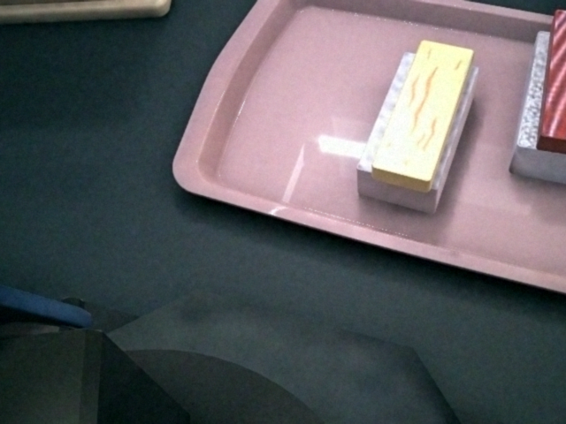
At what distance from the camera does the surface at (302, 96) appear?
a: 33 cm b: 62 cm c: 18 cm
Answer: a
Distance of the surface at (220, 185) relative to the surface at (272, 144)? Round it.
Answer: 3 cm
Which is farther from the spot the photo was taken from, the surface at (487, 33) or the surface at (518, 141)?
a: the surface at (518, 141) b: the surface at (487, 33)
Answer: b
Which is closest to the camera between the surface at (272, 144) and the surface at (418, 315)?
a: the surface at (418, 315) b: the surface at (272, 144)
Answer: a
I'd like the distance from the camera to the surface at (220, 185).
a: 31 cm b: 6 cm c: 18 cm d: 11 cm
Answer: a
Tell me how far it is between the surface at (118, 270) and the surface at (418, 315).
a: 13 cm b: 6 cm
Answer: a
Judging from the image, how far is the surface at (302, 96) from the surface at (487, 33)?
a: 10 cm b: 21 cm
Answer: a
